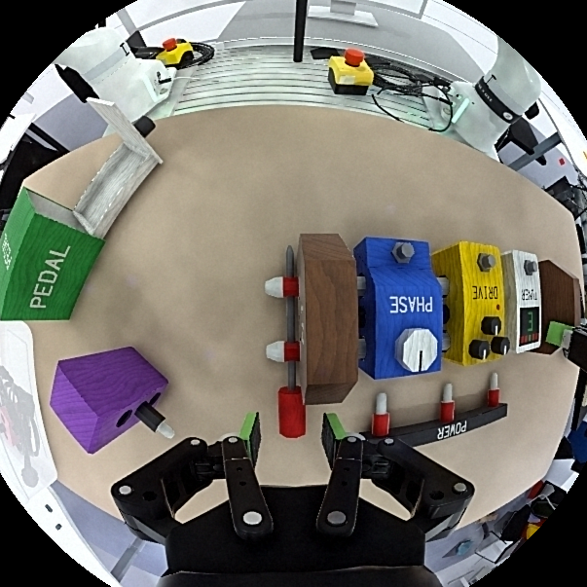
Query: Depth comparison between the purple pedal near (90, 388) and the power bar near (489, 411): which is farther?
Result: power bar
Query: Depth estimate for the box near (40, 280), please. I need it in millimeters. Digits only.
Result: 126
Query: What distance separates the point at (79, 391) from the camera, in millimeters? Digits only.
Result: 91
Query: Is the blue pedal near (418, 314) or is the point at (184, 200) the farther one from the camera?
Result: point at (184, 200)
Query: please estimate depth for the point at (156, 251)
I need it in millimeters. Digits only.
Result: 194
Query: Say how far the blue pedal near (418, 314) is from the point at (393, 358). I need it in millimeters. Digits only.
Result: 33
